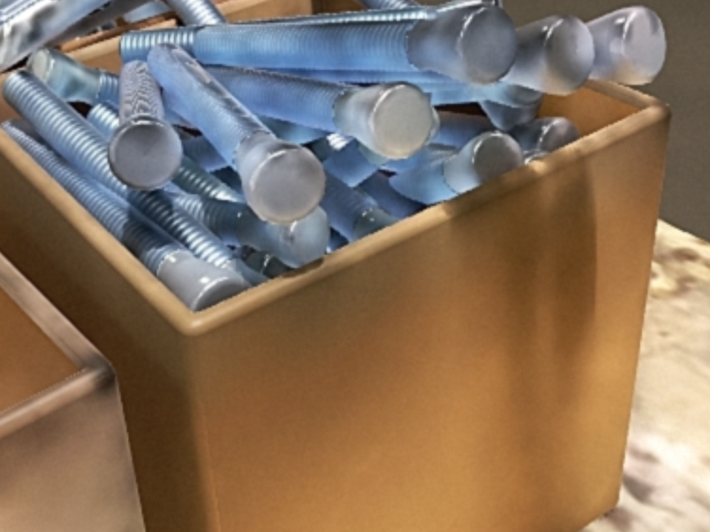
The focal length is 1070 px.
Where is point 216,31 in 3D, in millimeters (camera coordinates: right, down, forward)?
(-29, -50, 224)

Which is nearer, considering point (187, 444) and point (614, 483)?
point (187, 444)

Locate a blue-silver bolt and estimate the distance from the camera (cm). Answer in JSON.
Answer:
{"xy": [473, 44], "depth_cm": 16.3}

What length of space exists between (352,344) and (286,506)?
33mm

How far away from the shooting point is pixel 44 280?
219 mm

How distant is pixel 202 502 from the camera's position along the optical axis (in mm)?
184

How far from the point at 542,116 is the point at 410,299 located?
7.2 centimetres

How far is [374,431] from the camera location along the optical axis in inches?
7.90

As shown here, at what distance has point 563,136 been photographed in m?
0.23

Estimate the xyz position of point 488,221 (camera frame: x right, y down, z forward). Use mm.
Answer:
(23, -8, 194)

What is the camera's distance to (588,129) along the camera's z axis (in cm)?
23.3

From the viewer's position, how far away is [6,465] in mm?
148

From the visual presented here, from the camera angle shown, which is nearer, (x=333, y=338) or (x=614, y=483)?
(x=333, y=338)

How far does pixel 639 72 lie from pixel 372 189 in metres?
0.09

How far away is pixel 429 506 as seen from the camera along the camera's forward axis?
224mm

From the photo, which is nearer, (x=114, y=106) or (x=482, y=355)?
(x=482, y=355)

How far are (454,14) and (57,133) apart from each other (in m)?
0.09

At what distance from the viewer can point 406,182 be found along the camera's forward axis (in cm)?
24.1
